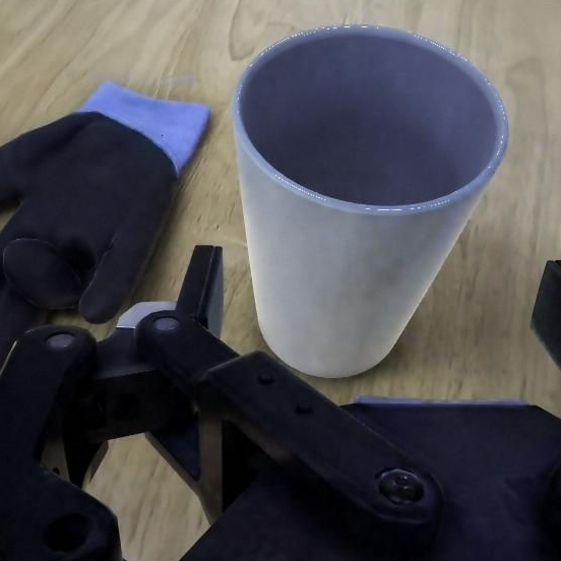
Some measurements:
The white mug — how wide is it in reality? -> 0.078 metres
What depth does the camera see the black glove at? -> 0.290 metres
Compute the norm of the vector from the white mug located at (379, 122) to the black glove located at (103, 243). -> 0.144 metres
What's the end-to-end length of the white mug? -> 0.122 metres
